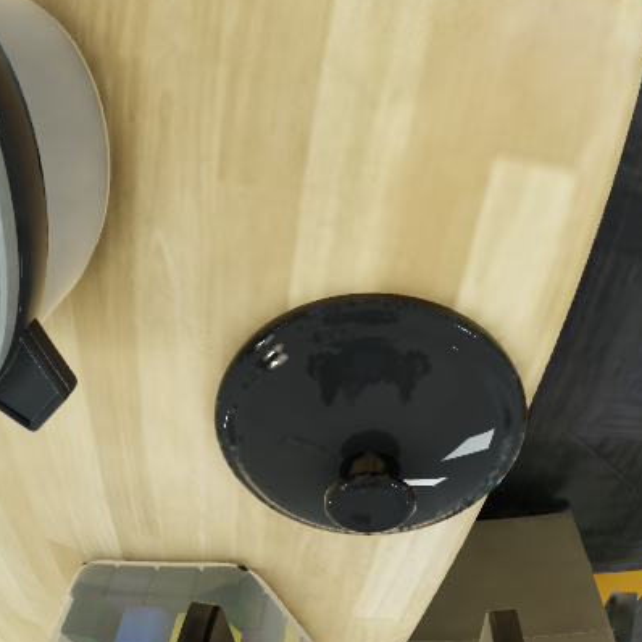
<question>The pot lid at pixel [407, 405] — depth?</question>
<answer>16.2 centimetres.</answer>
<question>What's the along-axis gap between the gripper tips and the point at [544, 347]?</question>
<answer>8.3 centimetres.</answer>
<question>How far in front of the end effector tip, along its axis, is the point at [486, 120]?</question>
<answer>7.2 centimetres.</answer>
<question>Whether the point at [486, 120] is to the gripper's right. Answer yes or no.</question>
<answer>Yes.</answer>
<question>Which horizontal and vertical shift centers the end effector on the pot lid at pixel [407, 405]?</question>
<answer>1.5 centimetres right / 2.2 centimetres up.</answer>
<question>What left/right and up/down correction puts the point at [544, 347] dead ahead of the jaws?</question>
<answer>6.4 centimetres right / 3.5 centimetres up.</answer>
